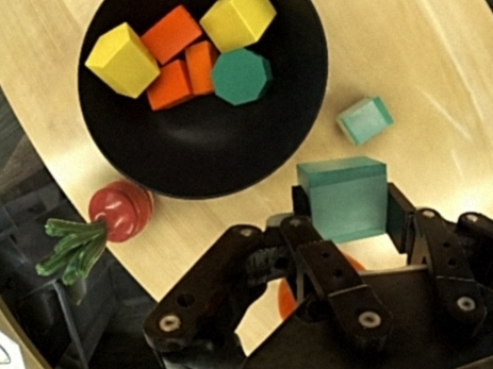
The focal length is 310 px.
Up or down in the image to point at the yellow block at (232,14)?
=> up
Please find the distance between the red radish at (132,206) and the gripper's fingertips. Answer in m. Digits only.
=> 0.162
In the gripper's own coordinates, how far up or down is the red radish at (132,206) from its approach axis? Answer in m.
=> down 0.029
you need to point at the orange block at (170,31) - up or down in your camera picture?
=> up
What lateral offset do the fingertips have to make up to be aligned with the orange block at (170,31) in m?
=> left 0.107
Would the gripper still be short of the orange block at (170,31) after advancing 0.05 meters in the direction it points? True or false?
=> true
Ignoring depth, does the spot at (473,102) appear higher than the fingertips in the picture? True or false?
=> true
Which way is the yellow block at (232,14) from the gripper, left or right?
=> left
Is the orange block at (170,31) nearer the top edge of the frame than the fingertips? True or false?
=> true
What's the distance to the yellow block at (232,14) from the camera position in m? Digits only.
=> 0.173
